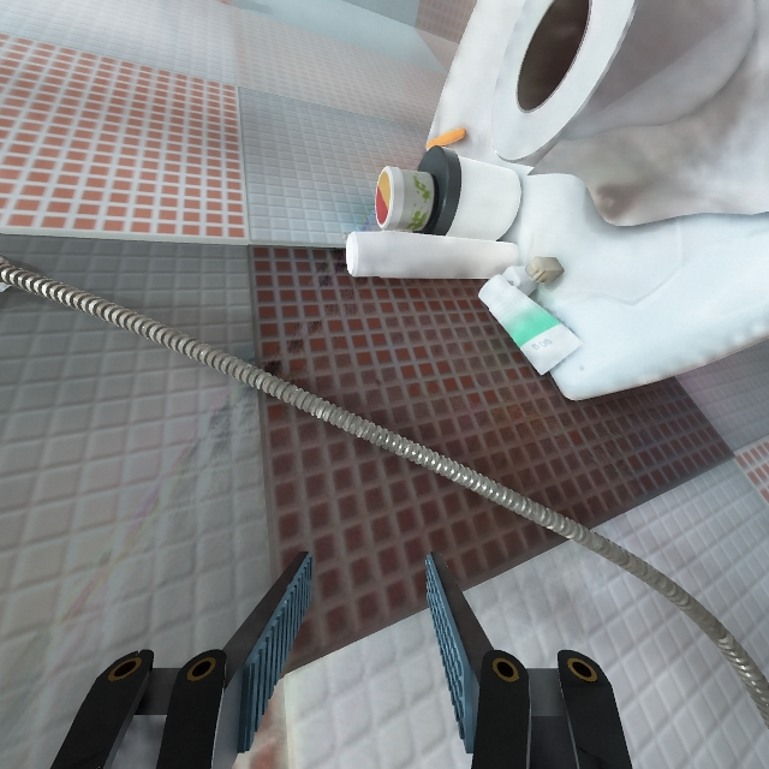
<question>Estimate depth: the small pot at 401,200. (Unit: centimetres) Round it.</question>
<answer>25 cm.</answer>
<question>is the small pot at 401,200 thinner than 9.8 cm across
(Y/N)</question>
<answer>Y.</answer>
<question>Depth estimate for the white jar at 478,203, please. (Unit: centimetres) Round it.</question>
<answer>28 cm.</answer>
